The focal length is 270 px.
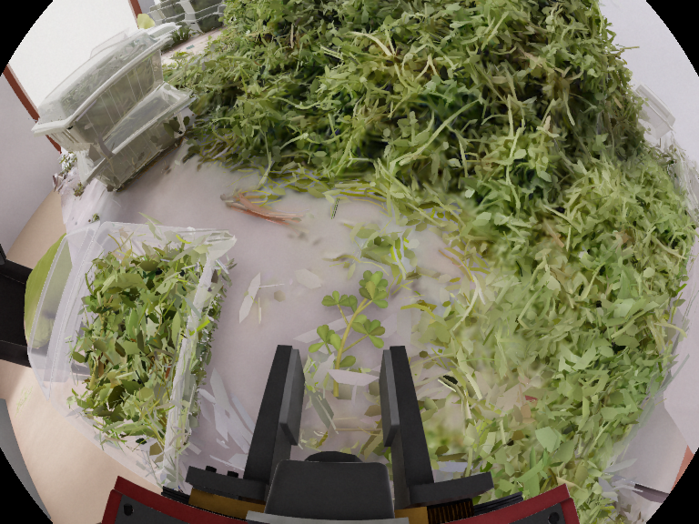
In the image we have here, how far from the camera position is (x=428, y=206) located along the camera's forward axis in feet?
0.600

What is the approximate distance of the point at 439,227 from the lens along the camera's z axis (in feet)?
0.574

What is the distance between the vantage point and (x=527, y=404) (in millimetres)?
121

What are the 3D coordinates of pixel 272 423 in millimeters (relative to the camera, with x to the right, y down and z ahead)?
(-27, 57, 82)

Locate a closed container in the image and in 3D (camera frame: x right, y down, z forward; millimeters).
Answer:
(102, 116), at (-200, -118, 133)

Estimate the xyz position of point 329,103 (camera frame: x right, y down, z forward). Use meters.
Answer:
(-0.016, -0.122, 0.184)

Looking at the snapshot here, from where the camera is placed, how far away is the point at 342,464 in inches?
1.79

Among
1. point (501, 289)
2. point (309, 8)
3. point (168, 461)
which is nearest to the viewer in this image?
point (168, 461)

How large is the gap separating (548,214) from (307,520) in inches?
8.97

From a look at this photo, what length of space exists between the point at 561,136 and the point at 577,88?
2.16 inches

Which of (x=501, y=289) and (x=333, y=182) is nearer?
(x=501, y=289)

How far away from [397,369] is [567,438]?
0.138 meters

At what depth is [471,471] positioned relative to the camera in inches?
4.27

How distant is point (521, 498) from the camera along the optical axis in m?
0.064

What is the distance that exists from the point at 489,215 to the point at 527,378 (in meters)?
0.109

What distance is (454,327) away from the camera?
141 mm

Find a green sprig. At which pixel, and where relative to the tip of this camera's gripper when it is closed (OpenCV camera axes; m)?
(375, 286), offset (0.018, -0.036, 0.027)

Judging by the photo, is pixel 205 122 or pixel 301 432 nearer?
pixel 301 432

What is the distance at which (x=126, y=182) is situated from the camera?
0.198 m
